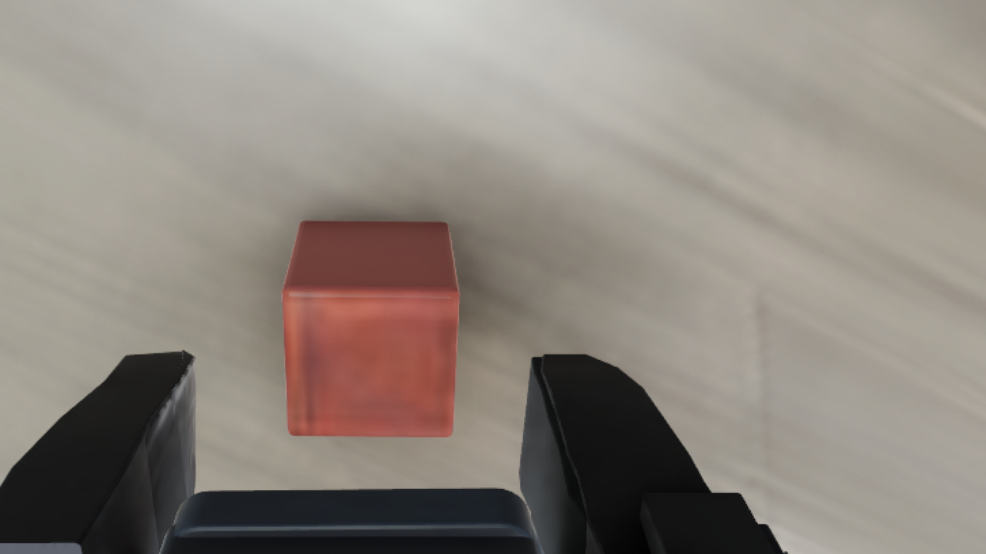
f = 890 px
The real width of the red cube @ column 393, row 371 is roughly 2.9 cm.
Along the camera's viewing axis, the red cube @ column 393, row 371 is 15.0 cm out.
